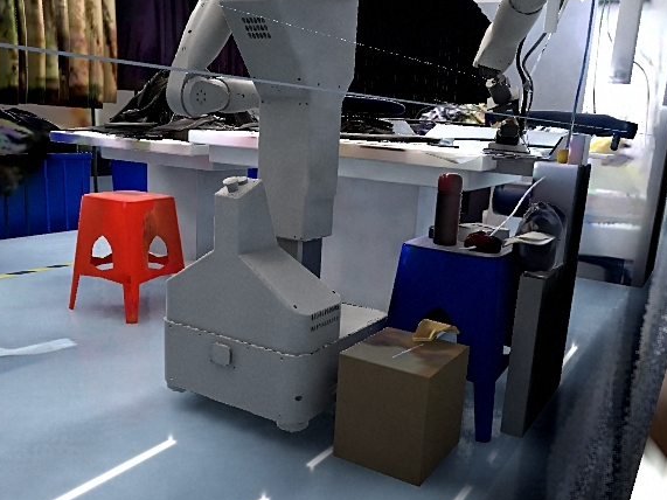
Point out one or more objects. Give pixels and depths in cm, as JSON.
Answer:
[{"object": "steam iron", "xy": [509, 140], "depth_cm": 191.0}, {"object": "red plastic stool", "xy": [101, 214], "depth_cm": 252.2}, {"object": "dark red bottle", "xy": [444, 230], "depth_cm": 174.5}]

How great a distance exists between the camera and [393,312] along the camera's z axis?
5.922 feet

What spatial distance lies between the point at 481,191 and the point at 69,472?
6.788ft

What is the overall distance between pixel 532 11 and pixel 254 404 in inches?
47.98

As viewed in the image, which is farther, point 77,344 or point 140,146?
point 140,146

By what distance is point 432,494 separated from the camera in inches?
56.30

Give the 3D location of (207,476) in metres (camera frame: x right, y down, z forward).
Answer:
(-0.297, 0.534, 1.471)

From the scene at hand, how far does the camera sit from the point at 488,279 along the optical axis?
5.404 feet

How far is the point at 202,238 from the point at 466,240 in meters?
1.950

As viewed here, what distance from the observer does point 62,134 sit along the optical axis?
286.4 cm

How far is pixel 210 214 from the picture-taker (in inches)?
133.08

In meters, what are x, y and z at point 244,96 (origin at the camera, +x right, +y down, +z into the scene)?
(-0.263, -0.456, 1.888)

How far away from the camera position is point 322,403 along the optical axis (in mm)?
1665

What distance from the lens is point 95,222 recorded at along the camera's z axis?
2539 mm

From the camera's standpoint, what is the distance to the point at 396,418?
146.2 centimetres

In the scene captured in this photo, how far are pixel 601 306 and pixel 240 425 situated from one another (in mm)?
2141

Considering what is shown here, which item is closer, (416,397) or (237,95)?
(416,397)

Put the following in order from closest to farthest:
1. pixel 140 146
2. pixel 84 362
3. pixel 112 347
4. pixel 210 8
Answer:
pixel 210 8
pixel 84 362
pixel 112 347
pixel 140 146
